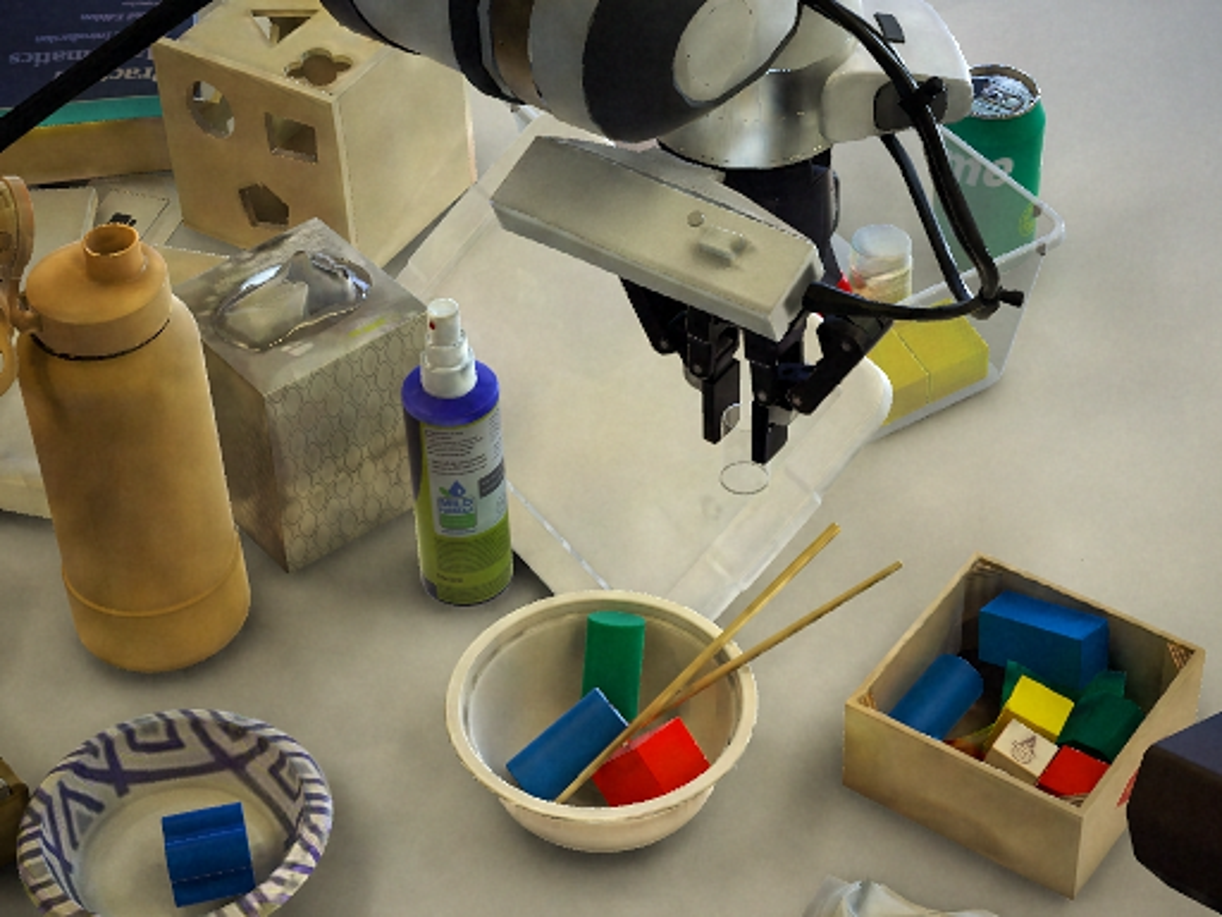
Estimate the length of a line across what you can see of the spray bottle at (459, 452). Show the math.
Real size ≈ 4.9 cm
Edge pixels: (408, 456), (503, 449)
Size in the image = √((503 - 408)² + (456 - 449)²) = 95 px
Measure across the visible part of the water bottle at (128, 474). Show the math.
Real size ≈ 9.0 cm
Edge pixels: (45, 491), (221, 456)
Size in the image = √((221 - 45)² + (491 - 456)²) = 179 px
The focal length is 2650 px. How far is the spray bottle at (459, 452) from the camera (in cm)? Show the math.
Depth = focal length × real size / size in the image = 2650 × 4.9 / 95 = 136.7 cm
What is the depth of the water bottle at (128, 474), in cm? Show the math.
Depth = focal length × real size / size in the image = 2650 × 9.0 / 179 = 133.2 cm
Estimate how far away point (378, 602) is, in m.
1.437
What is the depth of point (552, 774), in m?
1.300
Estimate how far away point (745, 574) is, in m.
1.363
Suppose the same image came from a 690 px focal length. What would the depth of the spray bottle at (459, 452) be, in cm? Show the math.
Depth = focal length × real size / size in the image = 690 × 4.9 / 95 = 35.6 cm
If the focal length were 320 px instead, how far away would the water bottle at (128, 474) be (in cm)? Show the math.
Depth = focal length × real size / size in the image = 320 × 9.0 / 179 = 16.1 cm
